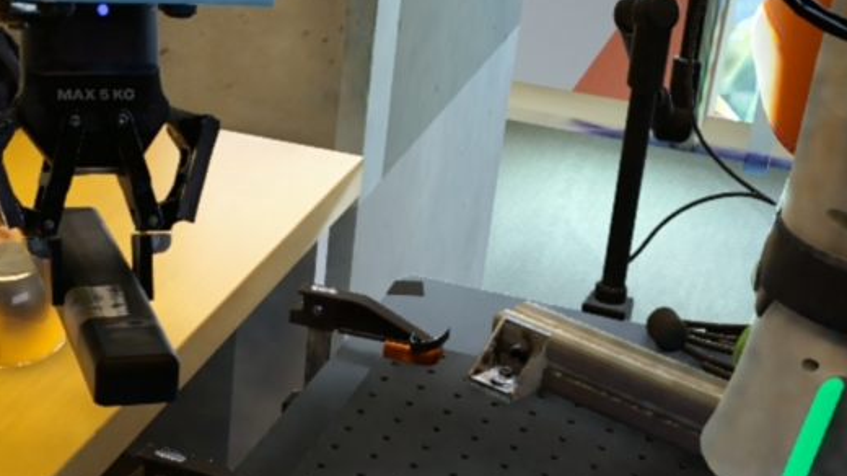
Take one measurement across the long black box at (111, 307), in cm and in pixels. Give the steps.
Real size ~ 4.7 cm
Edge pixels: (63, 327), (144, 294)
Size in pixels = sqrt((144 - 63)**2 + (327 - 294)**2) = 87 px
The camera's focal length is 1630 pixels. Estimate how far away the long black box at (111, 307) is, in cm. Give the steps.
Distance from the camera = focal length * real size / size in pixels = 1630 * 4.7 / 87 = 88.1 cm
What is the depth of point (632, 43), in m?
1.151
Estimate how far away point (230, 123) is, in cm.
153.6
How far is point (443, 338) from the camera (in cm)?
111.1
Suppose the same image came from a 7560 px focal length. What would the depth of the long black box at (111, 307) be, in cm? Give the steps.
Distance from the camera = focal length * real size / size in pixels = 7560 * 4.7 / 87 = 408.4 cm
